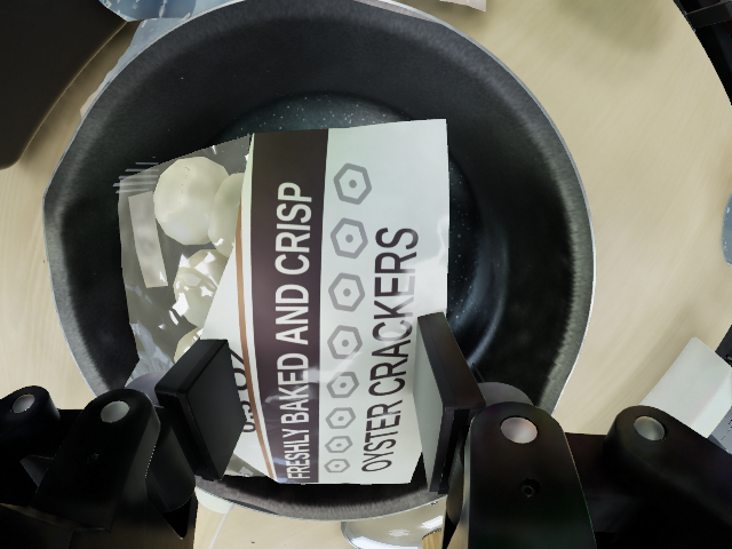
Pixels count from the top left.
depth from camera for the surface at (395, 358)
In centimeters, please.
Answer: About 7 centimeters from the camera.
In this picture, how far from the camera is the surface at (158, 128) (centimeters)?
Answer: Around 9 centimeters.
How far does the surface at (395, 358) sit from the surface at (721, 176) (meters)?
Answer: I'd say 0.31 meters.
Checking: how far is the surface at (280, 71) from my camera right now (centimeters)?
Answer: Looks like 9 centimeters.
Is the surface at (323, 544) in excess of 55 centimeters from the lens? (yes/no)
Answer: No
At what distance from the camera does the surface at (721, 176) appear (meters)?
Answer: About 0.14 meters.
